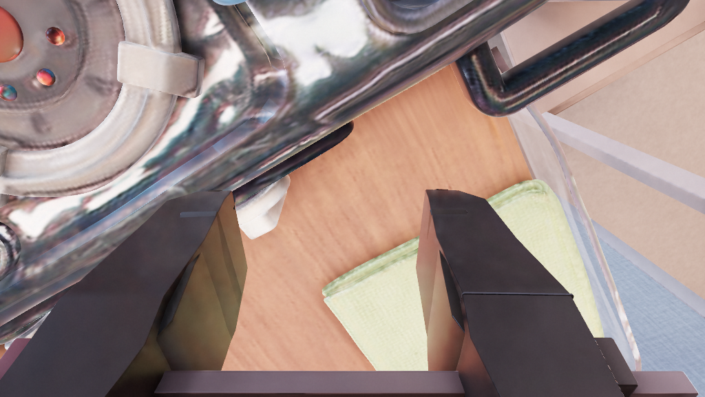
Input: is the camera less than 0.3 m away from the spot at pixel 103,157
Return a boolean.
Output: True
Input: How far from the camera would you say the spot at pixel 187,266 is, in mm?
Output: 65
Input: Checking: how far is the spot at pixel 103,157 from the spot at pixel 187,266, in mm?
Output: 62
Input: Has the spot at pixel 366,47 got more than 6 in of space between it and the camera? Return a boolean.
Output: False
